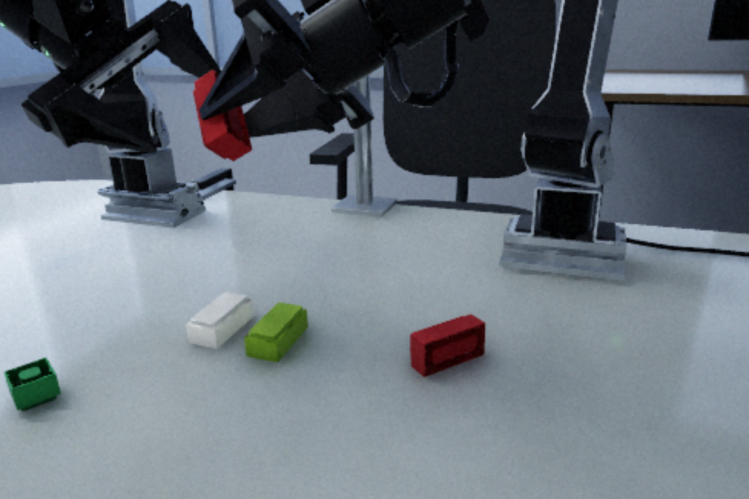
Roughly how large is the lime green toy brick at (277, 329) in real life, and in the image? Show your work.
Actual size ≈ 6.5 cm
Edge pixels: (254, 357), (298, 305)
Size in pixels = sqrt((298 - 254)^2 + (357 - 305)^2) = 68 px
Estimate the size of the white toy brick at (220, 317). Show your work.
Actual size ≈ 6.6 cm
Edge pixels: (193, 343), (245, 296)
Size in pixels = sqrt((245 - 193)^2 + (343 - 296)^2) = 70 px
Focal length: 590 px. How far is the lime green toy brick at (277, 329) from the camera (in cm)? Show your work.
Depth = focal length * actual size / size in pixels = 590 * 6.5 / 68 = 56.4 cm
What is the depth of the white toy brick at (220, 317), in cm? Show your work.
Depth = focal length * actual size / size in pixels = 590 * 6.6 / 70 = 55.6 cm
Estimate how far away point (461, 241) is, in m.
0.756
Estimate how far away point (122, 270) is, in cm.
70.2
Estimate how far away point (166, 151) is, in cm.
85.3
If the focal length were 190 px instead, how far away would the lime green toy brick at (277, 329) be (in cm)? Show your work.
Depth = focal length * actual size / size in pixels = 190 * 6.5 / 68 = 18.2 cm
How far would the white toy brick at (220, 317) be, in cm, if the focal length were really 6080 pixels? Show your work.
Depth = focal length * actual size / size in pixels = 6080 * 6.6 / 70 = 573.3 cm
